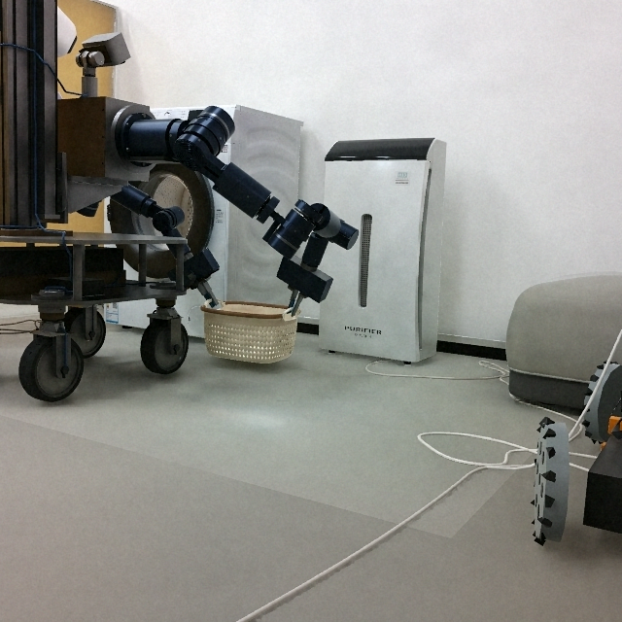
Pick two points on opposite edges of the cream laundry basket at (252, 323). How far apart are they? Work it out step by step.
Real size ~ 28.4 cm
Edges: (204, 326), (295, 336)
Apparent size = sqrt((295 - 204)**2 + (336 - 326)**2) = 92 px
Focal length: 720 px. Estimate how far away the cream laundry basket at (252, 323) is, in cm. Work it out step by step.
Distance = focal length * real size / apparent size = 720 * 28.4 / 92 = 222.3 cm
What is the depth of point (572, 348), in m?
1.789
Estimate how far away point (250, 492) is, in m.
1.230
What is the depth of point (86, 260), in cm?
191.4
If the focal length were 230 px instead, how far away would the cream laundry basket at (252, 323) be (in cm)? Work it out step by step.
Distance = focal length * real size / apparent size = 230 * 28.4 / 92 = 71.0 cm
